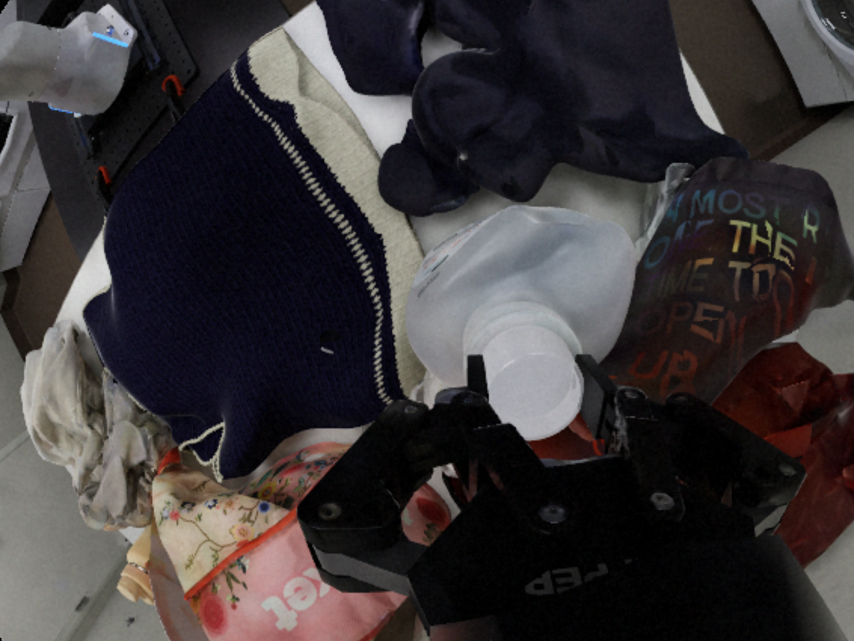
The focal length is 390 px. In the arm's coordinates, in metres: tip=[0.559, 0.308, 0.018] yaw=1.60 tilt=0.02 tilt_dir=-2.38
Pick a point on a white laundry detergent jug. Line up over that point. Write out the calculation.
White laundry detergent jug: at (477, 303)
Where the gripper would land: (523, 358)
Offset right in the picture: about -0.022 m
Offset up in the picture: about 0.019 m
Picture right, in the arm's axes = (cos(yaw), sin(yaw)) = (cos(1.60), sin(1.60)) = (-0.029, 1.000)
Picture up, in the arm's axes = (-sin(yaw), cos(yaw)) = (-1.000, -0.029)
Move = offset right * picture right + offset up * picture up = -0.022 * (-0.029, 1.000) + 0.019 * (-1.000, -0.029) = (-0.018, -0.023) m
Goal = tip + move = (0.559, 0.308) + (-0.018, -0.023) = (0.541, 0.285) m
Distance to move = sqrt((-0.018)^2 + (-0.023)^2) = 0.029 m
Already lined up (within 0.02 m)? 0.029 >= 0.02, so no
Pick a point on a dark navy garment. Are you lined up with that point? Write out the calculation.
Dark navy garment: at (596, 97)
Where the gripper would land: (523, 358)
Offset right in the picture: about 0.087 m
Offset up in the picture: about 0.176 m
Picture right, in the arm's axes = (cos(yaw), sin(yaw)) = (cos(1.60), sin(1.60)) = (-0.029, 1.000)
Picture up, in the arm's axes = (-sin(yaw), cos(yaw)) = (-1.000, -0.029)
Move = offset right * picture right + offset up * picture up = 0.087 * (-0.029, 1.000) + 0.176 * (-1.000, -0.029) = (-0.179, 0.082) m
Goal = tip + move = (0.559, 0.308) + (-0.179, 0.082) = (0.380, 0.390) m
Distance to move = sqrt((-0.179)^2 + 0.082^2) = 0.197 m
Lined up (within 0.02 m)? 0.197 >= 0.02, so no
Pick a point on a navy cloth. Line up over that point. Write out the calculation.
Navy cloth: at (242, 331)
Where the gripper would land: (523, 358)
Offset right in the picture: about -0.295 m
Offset up in the picture: about -0.065 m (measured in the arm's xy plane; from this camera angle, the point appears above the landing spot)
Picture right, in the arm's axes = (cos(yaw), sin(yaw)) = (cos(1.60), sin(1.60)) = (-0.029, 1.000)
Picture up, in the arm's axes = (-sin(yaw), cos(yaw)) = (-1.000, -0.029)
Move = offset right * picture right + offset up * picture up = -0.295 * (-0.029, 1.000) + (-0.065) * (-1.000, -0.029) = (0.074, -0.293) m
Goal = tip + move = (0.559, 0.308) + (0.074, -0.293) = (0.633, 0.015) m
Distance to move = sqrt(0.074^2 + (-0.293)^2) = 0.302 m
Already lined up (within 0.02 m)? 0.302 >= 0.02, so no
